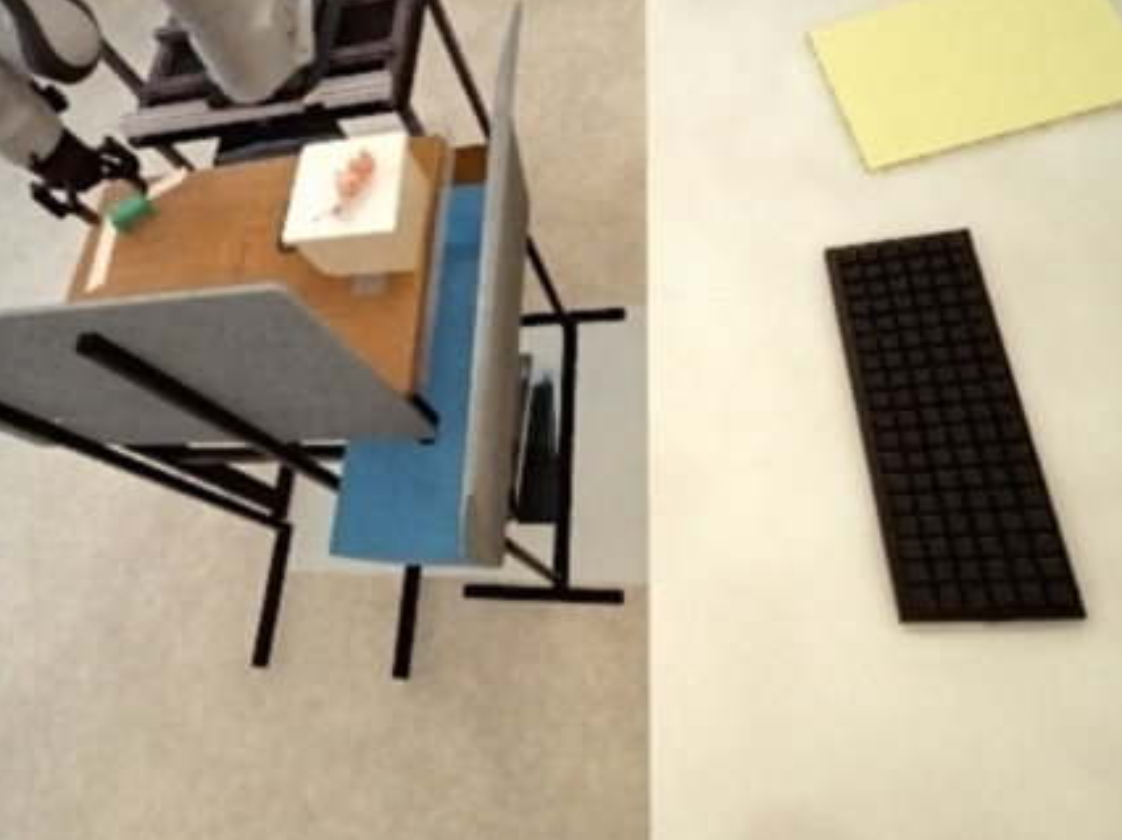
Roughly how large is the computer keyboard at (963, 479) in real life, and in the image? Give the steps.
Actual size ≈ 35.0 cm
Edges: (912, 237), (993, 621)
Size in pixels = √((993 - 912)² + (621 - 237)²) = 392 px
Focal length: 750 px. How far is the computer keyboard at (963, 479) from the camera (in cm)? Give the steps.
Depth = focal length · actual size / size in pixels = 750 · 35.0 / 392 = 67.0 cm
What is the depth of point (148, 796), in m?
1.475
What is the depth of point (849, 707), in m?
0.602
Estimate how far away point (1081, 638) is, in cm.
57.7
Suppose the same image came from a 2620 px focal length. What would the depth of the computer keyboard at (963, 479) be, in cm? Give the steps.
Depth = focal length · actual size / size in pixels = 2620 · 35.0 / 392 = 233.9 cm
